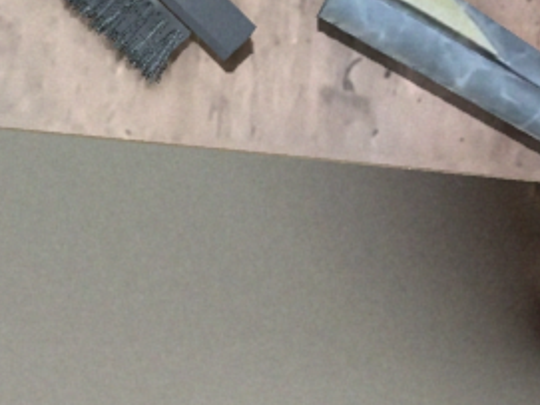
Between point (465,30) and point (489,98), what's the distance in cm? A rough figure will do. Answer in JSON. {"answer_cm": 4}
Roughly how far is point (415,6) from point (431,20) in the actual scene in cm? A rough figure will do. Answer in JSON. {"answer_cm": 1}
What's the distance from my viewpoint to point (499,108) in cm? A rough figure will do. Answer in JSON. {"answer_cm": 50}
How far is point (465,30) from where the picture was taken in cm? A rough figure will do. Answer in JSON. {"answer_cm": 51}
what is distance of point (487,54) to the camera
Report lengths in cm. A rough figure will do. Answer in JSON. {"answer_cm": 52}
Is point (511,48) more than 31 centimeters from where the picture was taken? Answer in JSON. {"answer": true}
Depth estimate for point (431,20), please. Report lengths in cm. A rough figure will do. Answer in JSON. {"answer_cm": 51}
So how far away from us is point (489,98) in this picture in cm? A rough figure will do. Answer in JSON. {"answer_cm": 50}
